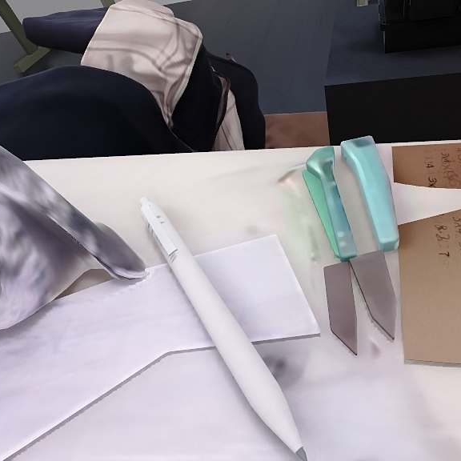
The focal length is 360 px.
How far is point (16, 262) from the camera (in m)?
0.134
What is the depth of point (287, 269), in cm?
14.5
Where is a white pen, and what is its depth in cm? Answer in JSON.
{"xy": [201, 294], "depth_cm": 13.2}
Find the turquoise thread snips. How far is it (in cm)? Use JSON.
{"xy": [325, 202], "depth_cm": 16.4}
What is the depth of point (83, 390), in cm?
12.7
